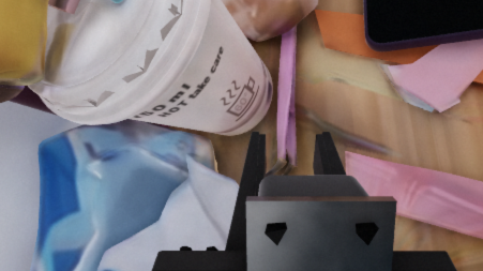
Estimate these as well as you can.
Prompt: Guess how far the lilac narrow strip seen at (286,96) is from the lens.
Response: Roughly 0.181 m.

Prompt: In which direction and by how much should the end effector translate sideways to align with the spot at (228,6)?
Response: Left by 0.040 m.

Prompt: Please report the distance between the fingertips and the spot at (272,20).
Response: Roughly 0.095 m.

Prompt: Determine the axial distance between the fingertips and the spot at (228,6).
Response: Roughly 0.090 m.

